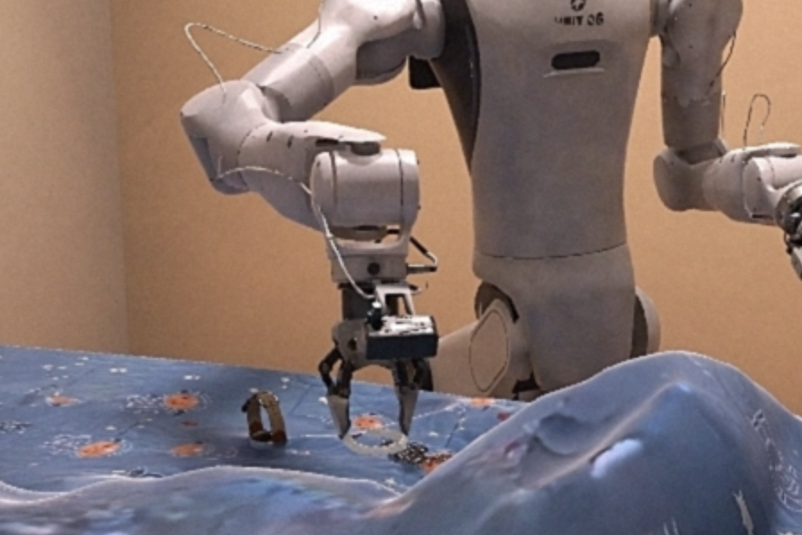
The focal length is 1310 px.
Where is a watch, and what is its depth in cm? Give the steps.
Location: (253, 417)
Edge pixels: (258, 394), (269, 448)
Apparent span = √((269 - 258)² + (448 - 394)²) = 55 px
Physical span ≈ 6.2 cm
Distance = focal length · physical span / apparent span = 1310 · 6.2 / 55 = 147.7 cm
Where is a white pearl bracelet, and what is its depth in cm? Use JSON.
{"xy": [375, 450], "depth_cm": 127.6}
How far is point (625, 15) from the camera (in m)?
1.737
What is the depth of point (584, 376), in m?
1.837
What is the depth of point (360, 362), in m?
1.294
